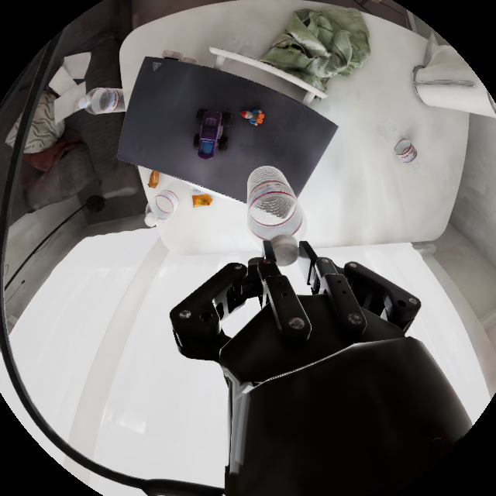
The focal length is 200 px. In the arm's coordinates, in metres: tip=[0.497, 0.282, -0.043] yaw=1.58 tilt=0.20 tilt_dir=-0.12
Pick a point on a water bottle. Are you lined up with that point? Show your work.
Water bottle: pixel (266, 222)
Going straight down, the gripper lands at: (282, 241)
Gap right in the image: about -0.015 m
Gap up in the image: about 0.016 m
Image right, in the arm's axes = (cos(yaw), sin(yaw)) = (cos(1.58), sin(1.58)) = (-0.009, 1.000)
Image up, in the arm's axes = (-sin(yaw), cos(yaw)) = (-1.000, -0.009)
Move = gap right * image right + gap up * image up = -0.015 * (-0.009, 1.000) + 0.016 * (-1.000, -0.009) = (-0.016, -0.015) m
New position = tip + move = (0.497, 0.282) + (-0.016, -0.015) = (0.481, 0.267) m
Distance to move = sqrt((-0.016)^2 + (-0.015)^2) = 0.022 m
Lined up (within 0.02 m)? 0.022 >= 0.02, so no
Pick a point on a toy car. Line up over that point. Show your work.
Toy car: pixel (207, 146)
Going straight down, the gripper lands at: (282, 241)
Gap right in the image: about -0.093 m
Gap up in the image: about 0.070 m
Image right, in the arm's axes = (cos(yaw), sin(yaw)) = (cos(1.58), sin(1.58)) = (-0.009, 1.000)
Image up, in the arm's axes = (-sin(yaw), cos(yaw)) = (-1.000, -0.009)
Move = gap right * image right + gap up * image up = -0.093 * (-0.009, 1.000) + 0.070 * (-1.000, -0.009) = (-0.069, -0.094) m
New position = tip + move = (0.497, 0.282) + (-0.069, -0.094) = (0.428, 0.188) m
Distance to move = sqrt((-0.069)^2 + (-0.094)^2) = 0.117 m
Lined up to begin with (within 0.02 m)? 0.117 >= 0.02, so no
